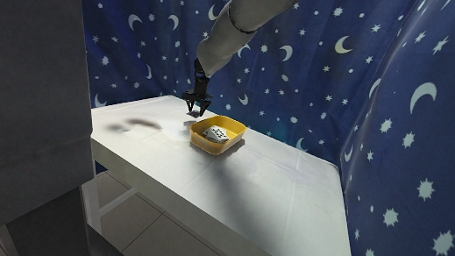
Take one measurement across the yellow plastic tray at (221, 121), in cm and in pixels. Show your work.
Actual span ≈ 17.9 cm
Edges: (197, 121), (234, 143)
Apparent span = √((234 - 197)² + (143 - 121)²) = 43 px
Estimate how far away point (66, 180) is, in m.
0.350
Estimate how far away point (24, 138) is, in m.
0.261
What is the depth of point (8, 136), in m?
0.245
